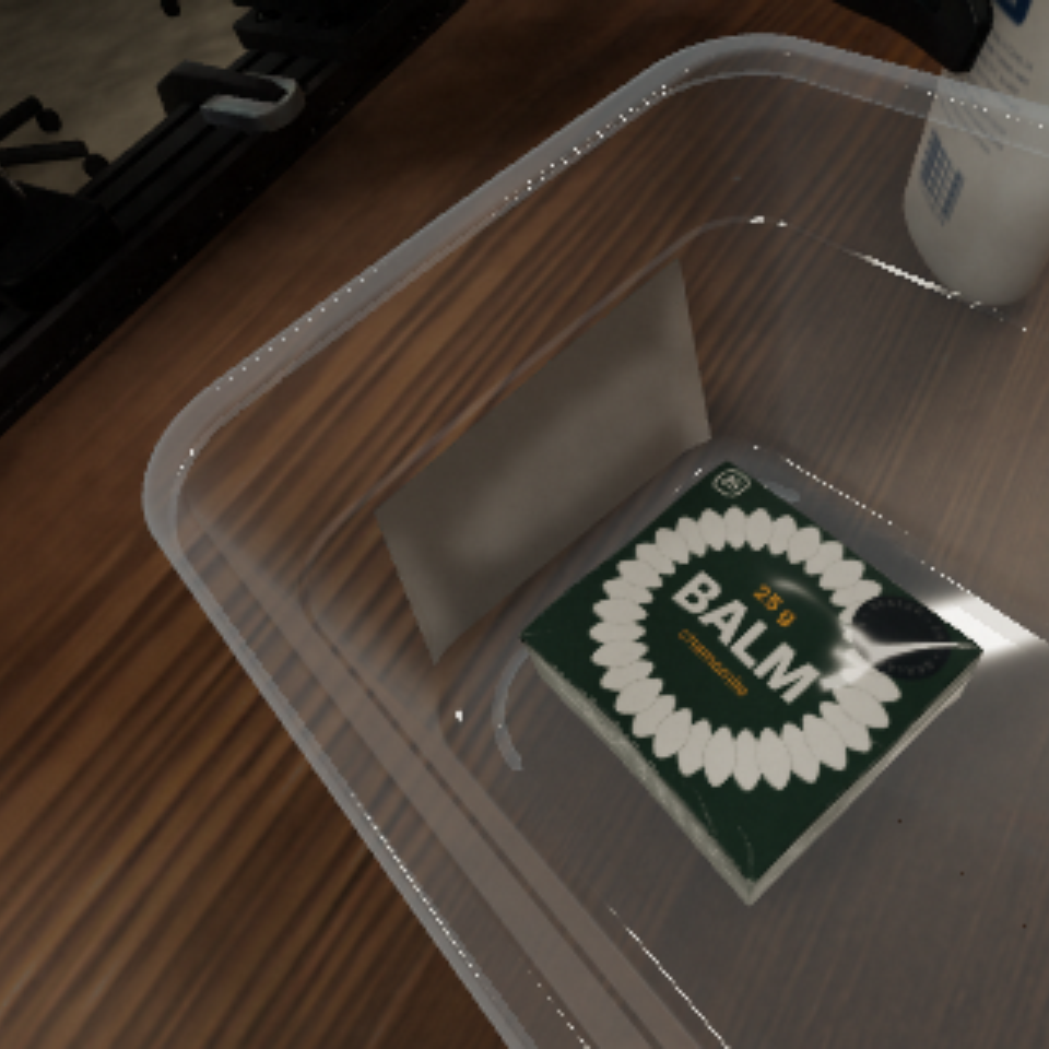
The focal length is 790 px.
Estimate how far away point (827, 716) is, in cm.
14.3
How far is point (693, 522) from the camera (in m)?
0.169
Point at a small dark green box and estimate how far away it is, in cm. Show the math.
Pixel: (794, 709)
Edges: (629, 541), (871, 783)
Apparent span = √((871 − 629)² + (783 − 541)²) = 342 px
Physical span ≈ 6.5 cm
Depth = focal length × physical span / apparent span = 790 × 6.5 / 342 = 15.0 cm
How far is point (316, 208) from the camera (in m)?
0.316
